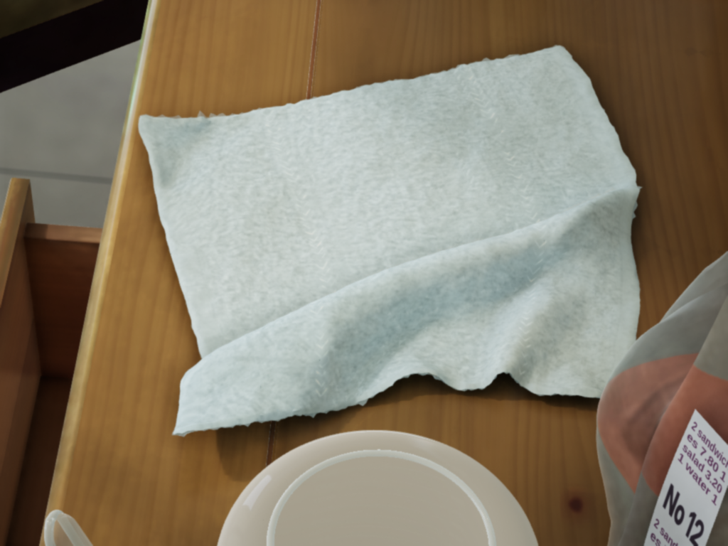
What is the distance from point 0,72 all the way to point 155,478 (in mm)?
453

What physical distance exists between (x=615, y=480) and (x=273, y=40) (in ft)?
1.187

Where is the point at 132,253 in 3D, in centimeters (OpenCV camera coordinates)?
(-10.3, -0.9, 83.6)

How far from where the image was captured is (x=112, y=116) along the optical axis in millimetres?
2122

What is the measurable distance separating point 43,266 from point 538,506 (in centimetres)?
37.4

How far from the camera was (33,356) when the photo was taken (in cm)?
107.0

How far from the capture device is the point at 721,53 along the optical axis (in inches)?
36.98

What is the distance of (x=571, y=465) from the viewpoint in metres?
0.772

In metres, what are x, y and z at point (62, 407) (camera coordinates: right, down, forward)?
(-0.174, 0.078, 1.084)

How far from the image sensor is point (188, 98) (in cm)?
90.2

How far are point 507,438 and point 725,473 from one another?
0.691ft

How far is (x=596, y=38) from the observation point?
94.3 cm

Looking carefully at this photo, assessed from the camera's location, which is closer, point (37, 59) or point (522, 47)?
point (522, 47)

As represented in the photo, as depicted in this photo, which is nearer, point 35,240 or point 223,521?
point 223,521

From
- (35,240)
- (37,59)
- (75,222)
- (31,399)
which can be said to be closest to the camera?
(35,240)

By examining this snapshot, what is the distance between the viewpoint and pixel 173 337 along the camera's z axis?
806 millimetres

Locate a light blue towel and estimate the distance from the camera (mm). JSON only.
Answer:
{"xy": [342, 230], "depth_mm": 842}

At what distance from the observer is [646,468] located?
627 mm
